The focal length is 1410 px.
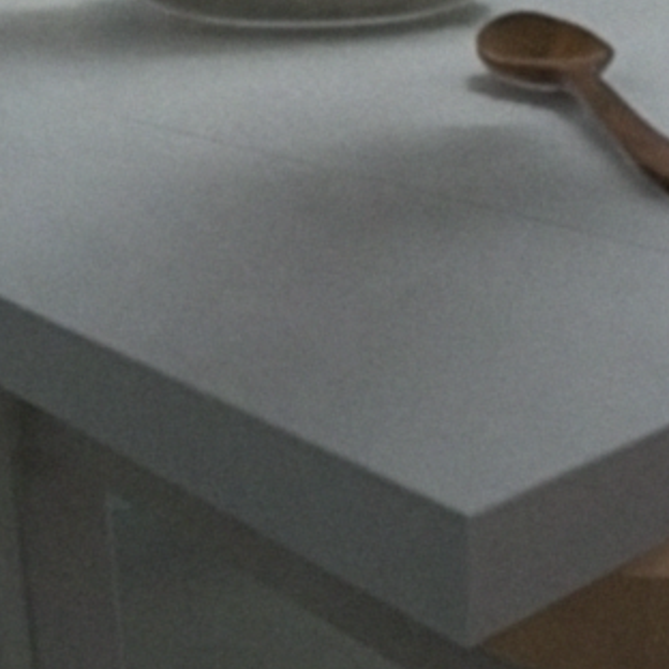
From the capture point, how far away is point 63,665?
980 mm

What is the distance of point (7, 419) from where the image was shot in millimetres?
905

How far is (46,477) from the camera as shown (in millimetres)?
933

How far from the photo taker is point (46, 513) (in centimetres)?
94.0

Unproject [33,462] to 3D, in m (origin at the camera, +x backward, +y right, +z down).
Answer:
(-0.924, -0.195, 0.083)

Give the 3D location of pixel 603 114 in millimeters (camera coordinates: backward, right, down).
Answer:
(-362, 70, -57)

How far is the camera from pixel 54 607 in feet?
3.161

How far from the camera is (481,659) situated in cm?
62.3

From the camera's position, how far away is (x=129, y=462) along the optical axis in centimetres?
83.1

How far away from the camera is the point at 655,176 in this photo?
311 mm
